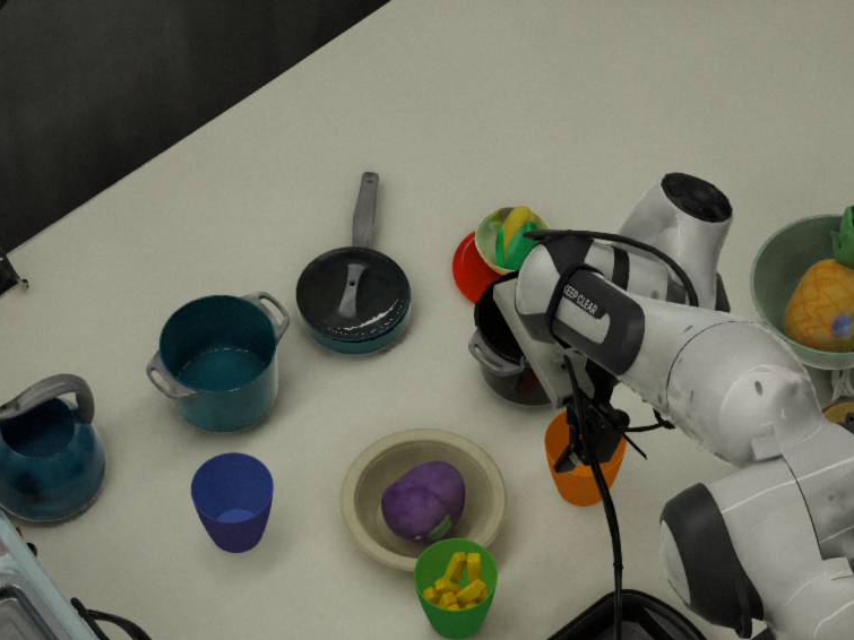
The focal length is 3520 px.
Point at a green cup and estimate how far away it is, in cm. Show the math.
Location: (424, 578)
Opposite edges: (455, 538), (455, 638)
Span in pixels = 638 - 538 = 100 px
True span ~ 9.7 cm
Depth = focal length * true span / span in pixels = 3520 * 9.7 / 100 = 341.4 cm
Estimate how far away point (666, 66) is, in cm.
368.2
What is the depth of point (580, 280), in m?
2.934
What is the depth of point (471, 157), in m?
3.613
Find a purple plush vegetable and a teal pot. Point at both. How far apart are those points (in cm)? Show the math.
Purple plush vegetable: at (433, 516), depth ~ 331.3 cm
Teal pot: at (238, 357), depth ~ 347.1 cm
Gap across the image ~ 24.8 cm
Depth gap = 347.1 - 331.3 = 15.8 cm
Straight-line distance = sqrt(gap across the image**2 + depth gap**2) = sqrt(24.8**2 + 15.8**2) = 29.4 cm
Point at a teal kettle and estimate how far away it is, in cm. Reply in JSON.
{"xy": [68, 470], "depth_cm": 333.4}
